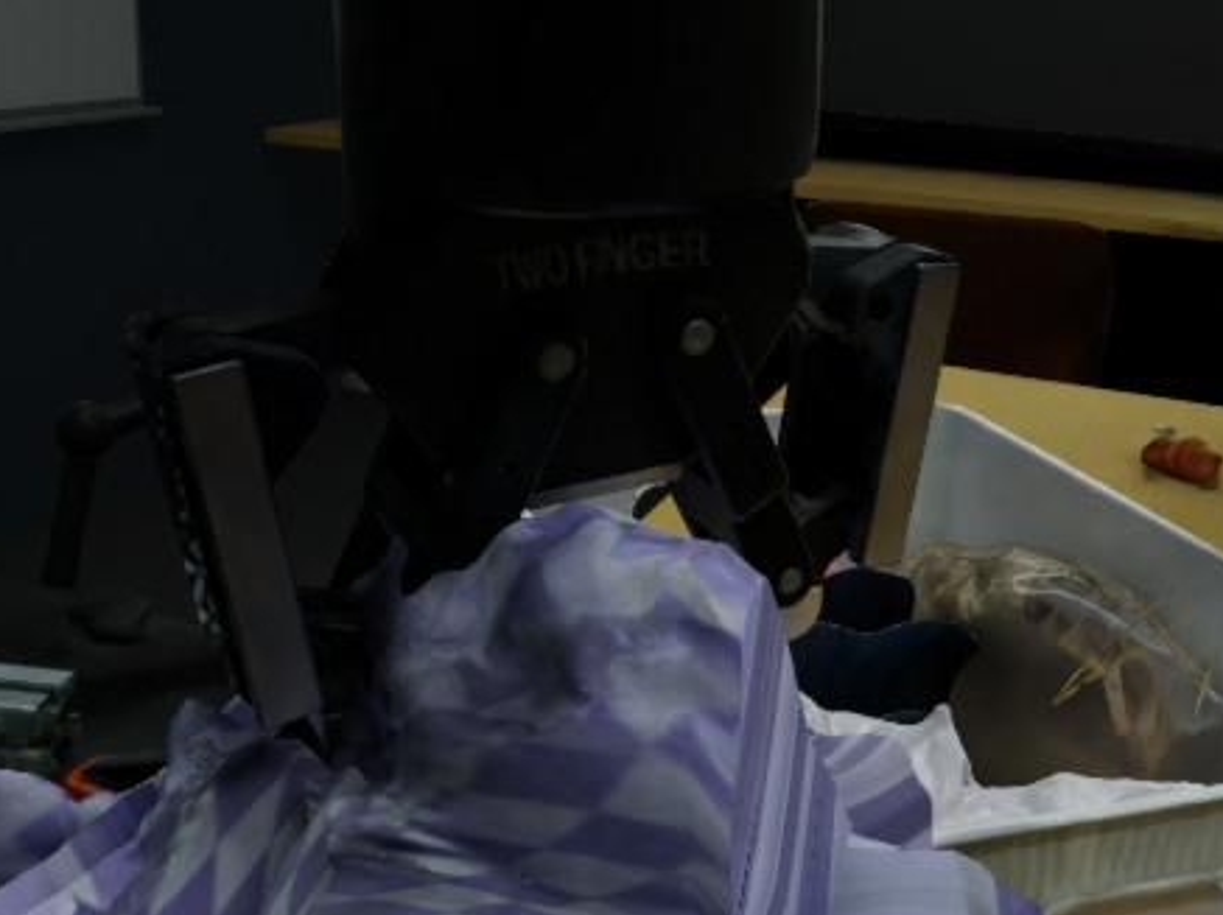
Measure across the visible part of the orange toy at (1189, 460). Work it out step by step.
Actual size: about 6.1 cm
Edge pixels: (1147, 442), (1216, 472)
Size in pixels = sqrt((1216 - 1147)^2 + (472 - 442)^2) = 75 px
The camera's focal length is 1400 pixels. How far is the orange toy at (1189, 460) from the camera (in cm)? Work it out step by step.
Depth = focal length * actual size / size in pixels = 1400 * 6.1 / 75 = 113.9 cm
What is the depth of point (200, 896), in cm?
21.2
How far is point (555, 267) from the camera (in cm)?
21.5
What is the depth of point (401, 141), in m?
0.194
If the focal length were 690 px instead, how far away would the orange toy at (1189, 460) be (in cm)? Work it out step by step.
Depth = focal length * actual size / size in pixels = 690 * 6.1 / 75 = 56.1 cm
